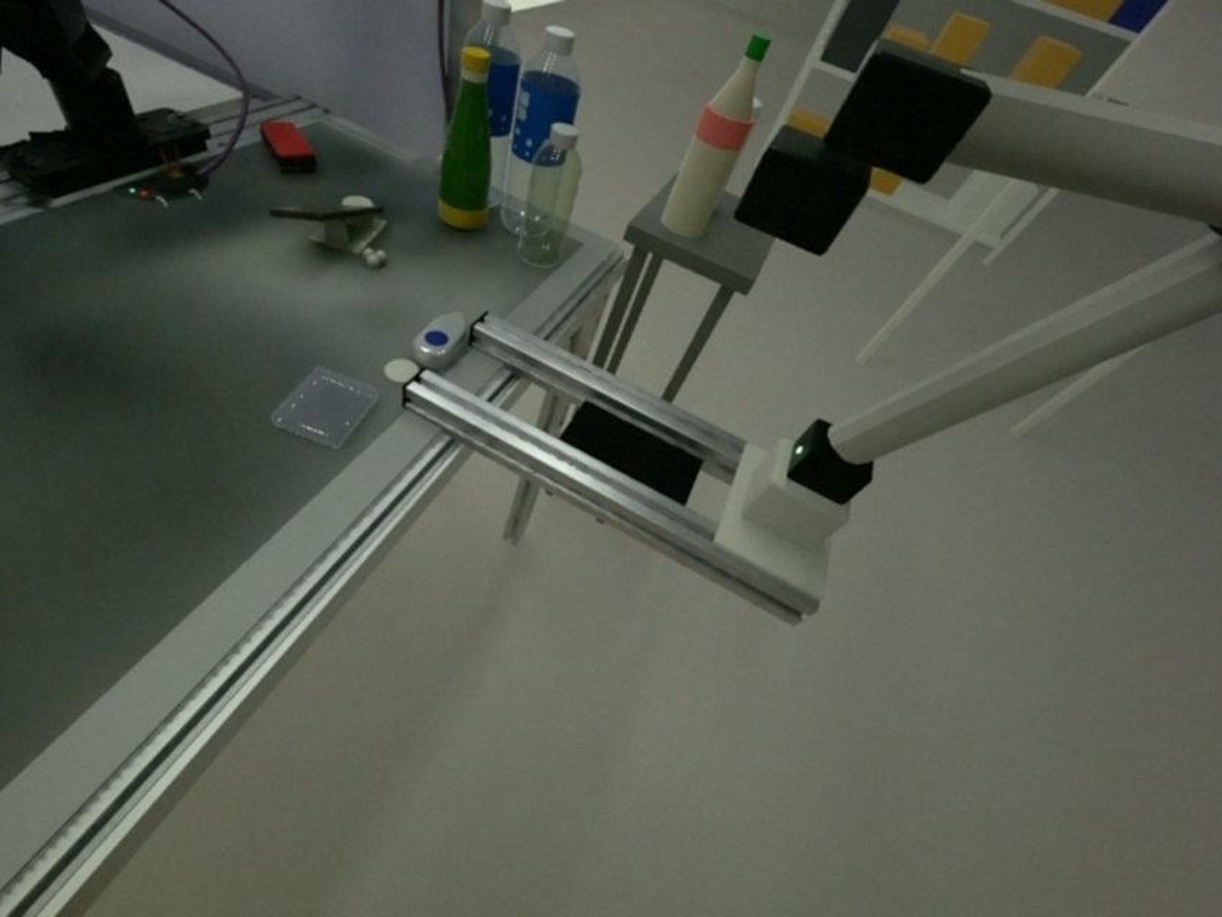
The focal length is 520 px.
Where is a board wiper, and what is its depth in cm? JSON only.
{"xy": [272, 133], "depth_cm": 64.3}
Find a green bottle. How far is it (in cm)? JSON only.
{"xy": [466, 175], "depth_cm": 57.9}
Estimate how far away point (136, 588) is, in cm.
31.7
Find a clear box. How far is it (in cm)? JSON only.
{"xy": [334, 416], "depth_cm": 41.0}
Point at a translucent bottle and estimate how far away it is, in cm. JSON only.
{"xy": [552, 156], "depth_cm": 52.9}
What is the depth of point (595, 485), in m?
0.404
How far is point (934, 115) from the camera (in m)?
0.187
